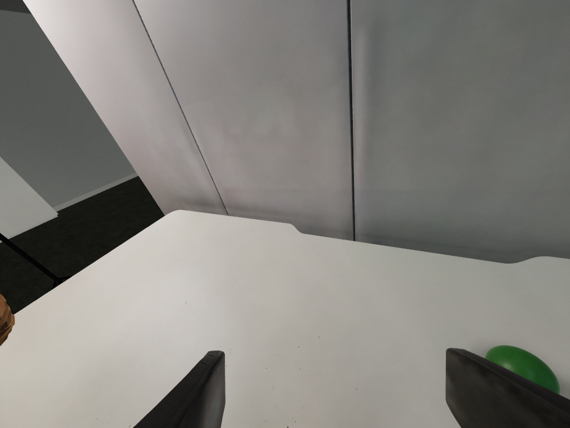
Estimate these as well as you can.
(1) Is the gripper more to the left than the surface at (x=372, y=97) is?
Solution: yes
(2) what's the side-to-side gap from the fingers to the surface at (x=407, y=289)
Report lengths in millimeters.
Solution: right 166
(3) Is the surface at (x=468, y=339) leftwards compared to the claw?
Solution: no
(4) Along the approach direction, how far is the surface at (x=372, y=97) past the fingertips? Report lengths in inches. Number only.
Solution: 9.0
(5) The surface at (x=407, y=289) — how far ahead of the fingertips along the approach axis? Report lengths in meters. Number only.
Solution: 0.218
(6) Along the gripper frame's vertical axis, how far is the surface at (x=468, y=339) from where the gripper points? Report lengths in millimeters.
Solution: down 94
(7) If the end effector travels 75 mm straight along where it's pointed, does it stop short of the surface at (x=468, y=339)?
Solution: yes
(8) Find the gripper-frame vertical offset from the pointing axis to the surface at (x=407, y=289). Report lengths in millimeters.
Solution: down 63
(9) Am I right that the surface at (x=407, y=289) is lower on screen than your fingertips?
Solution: no
